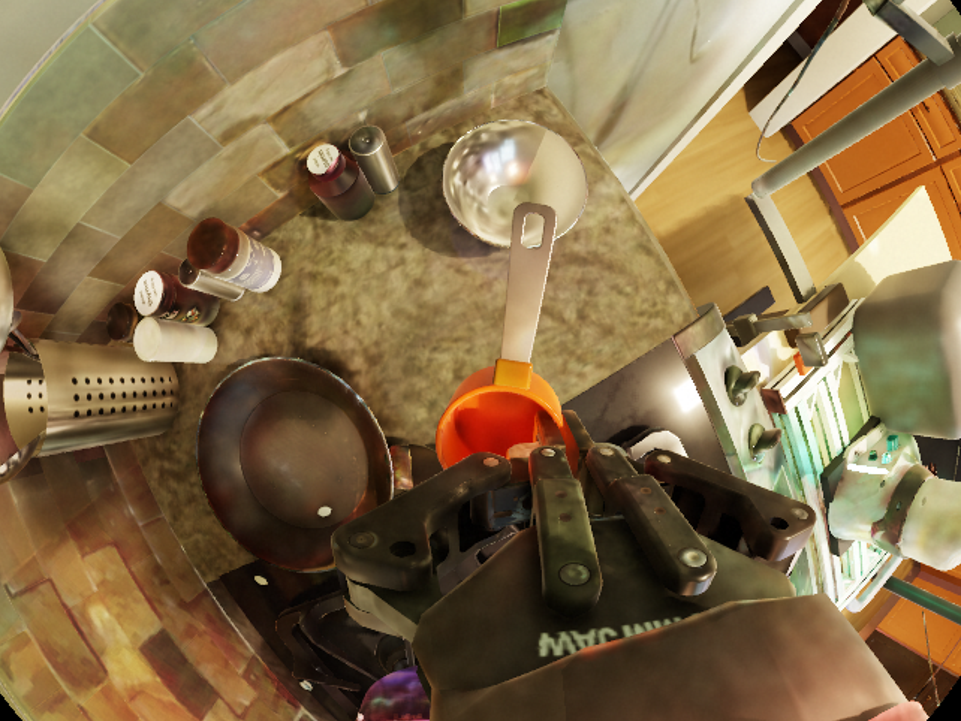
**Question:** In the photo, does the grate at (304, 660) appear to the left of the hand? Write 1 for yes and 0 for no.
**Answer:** 1

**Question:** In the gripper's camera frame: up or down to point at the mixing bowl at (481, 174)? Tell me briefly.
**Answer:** That's a move up.

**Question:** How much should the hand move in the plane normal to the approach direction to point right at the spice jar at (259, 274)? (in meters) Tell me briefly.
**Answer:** Move the gripper 0.231 m left and 0.065 m up.

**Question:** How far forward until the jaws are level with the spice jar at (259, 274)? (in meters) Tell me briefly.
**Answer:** The spice jar at (259, 274) is 0.175 m ahead.

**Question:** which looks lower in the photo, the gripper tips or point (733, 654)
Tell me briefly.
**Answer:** Point (733, 654) is lower in the photo.

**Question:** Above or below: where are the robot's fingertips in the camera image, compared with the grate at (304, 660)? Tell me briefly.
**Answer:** In the camera image, the robot's fingertips are above the grate at (304, 660).

